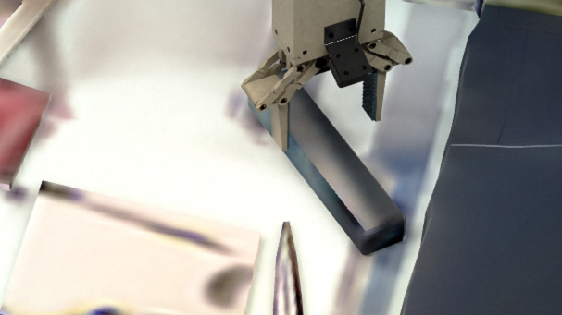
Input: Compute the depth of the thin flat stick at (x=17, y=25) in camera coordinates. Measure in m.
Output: 2.57
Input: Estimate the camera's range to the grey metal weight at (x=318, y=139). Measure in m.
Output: 2.44
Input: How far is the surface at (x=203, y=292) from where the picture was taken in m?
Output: 2.34
